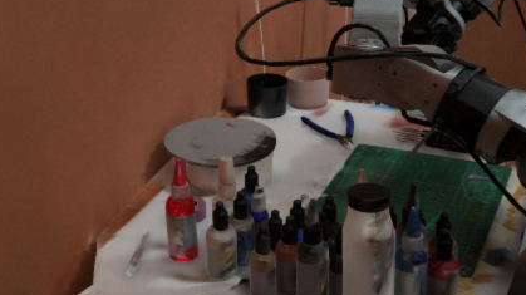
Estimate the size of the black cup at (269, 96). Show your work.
Real size: about 6.3 cm
Edge pixels: (247, 96), (287, 96)
Size in pixels = 287 - 247 = 40 px
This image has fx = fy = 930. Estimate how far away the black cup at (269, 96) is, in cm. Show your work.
Depth = focal length * real size / size in pixels = 930 * 6.3 / 40 = 146.5 cm
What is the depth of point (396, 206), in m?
1.198
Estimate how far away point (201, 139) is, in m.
1.288
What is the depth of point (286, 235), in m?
1.001
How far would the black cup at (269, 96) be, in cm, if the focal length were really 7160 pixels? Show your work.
Depth = focal length * real size / size in pixels = 7160 * 6.3 / 40 = 1127.7 cm
